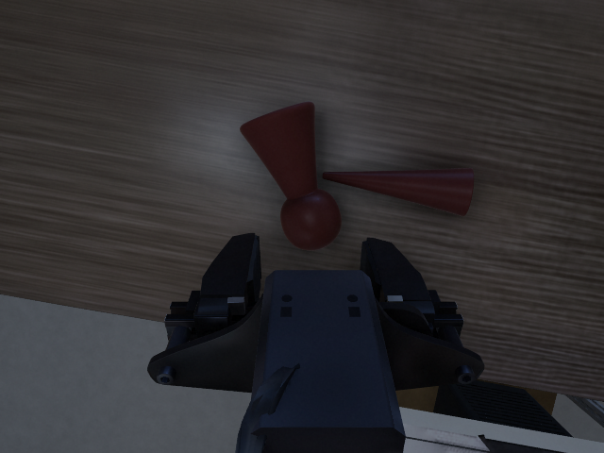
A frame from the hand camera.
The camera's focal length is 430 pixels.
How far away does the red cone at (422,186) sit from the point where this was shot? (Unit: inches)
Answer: 8.5in.
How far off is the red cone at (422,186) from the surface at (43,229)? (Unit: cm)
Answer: 20.8cm.
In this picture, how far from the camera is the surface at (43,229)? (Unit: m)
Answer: 0.242m.
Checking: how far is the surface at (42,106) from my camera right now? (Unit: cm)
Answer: 23.5cm.
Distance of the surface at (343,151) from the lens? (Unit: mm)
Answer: 233mm.
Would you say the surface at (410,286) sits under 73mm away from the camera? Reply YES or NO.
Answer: NO.
